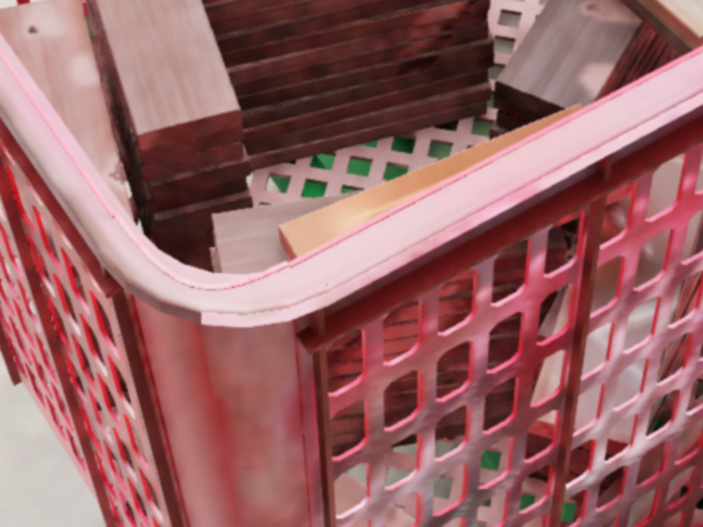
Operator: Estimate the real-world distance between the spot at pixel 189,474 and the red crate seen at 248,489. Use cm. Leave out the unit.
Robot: 3.2
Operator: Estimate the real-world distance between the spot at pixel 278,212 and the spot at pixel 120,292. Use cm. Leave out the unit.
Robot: 26.5
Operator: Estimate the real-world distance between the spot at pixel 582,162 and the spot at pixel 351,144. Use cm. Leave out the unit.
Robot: 49.7
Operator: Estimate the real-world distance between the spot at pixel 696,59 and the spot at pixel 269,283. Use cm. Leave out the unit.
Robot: 14.7
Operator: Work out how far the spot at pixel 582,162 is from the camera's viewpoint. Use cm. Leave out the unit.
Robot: 57.4
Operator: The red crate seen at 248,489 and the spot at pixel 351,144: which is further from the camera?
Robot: spot at pixel 351,144
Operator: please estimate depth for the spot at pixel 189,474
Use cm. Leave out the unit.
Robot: 67.0
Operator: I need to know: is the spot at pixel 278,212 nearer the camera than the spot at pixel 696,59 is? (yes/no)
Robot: no
